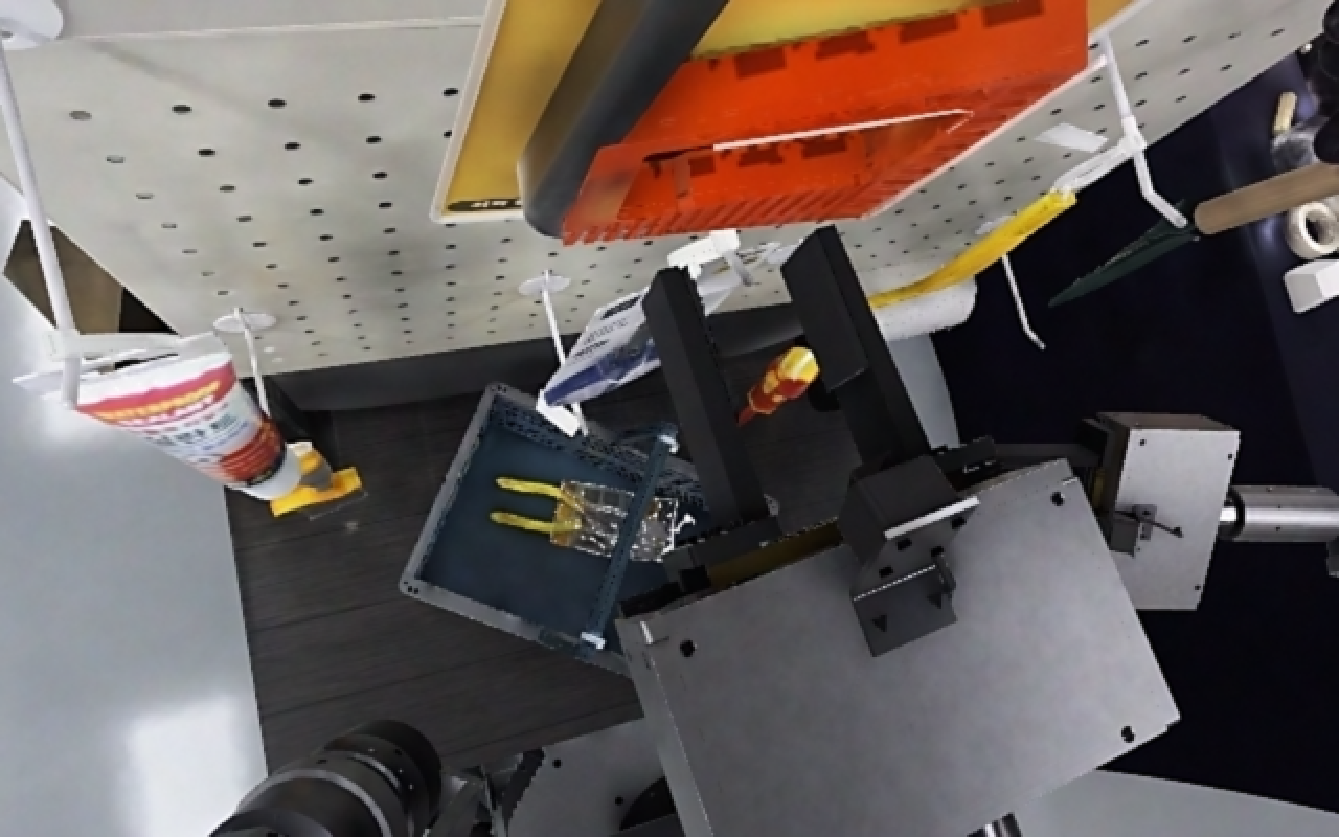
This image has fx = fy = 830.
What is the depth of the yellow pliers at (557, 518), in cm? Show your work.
True span ~ 6.7 cm
Opposite edges: (552, 543), (566, 481)
Span in the image = sqrt((566 - 552)**2 + (543 - 481)**2) = 64 px
Depth = focal length * true span / span in the image = 830 * 6.7 / 64 = 86.9 cm
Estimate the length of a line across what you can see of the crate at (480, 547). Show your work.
True span ~ 20.1 cm
Opposite edges: (524, 638), (604, 425)
Span in the image = sqrt((604 - 524)**2 + (638 - 425)**2) = 228 px
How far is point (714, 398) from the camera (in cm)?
23.9
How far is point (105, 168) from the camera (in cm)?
29.6
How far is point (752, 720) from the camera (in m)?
0.214
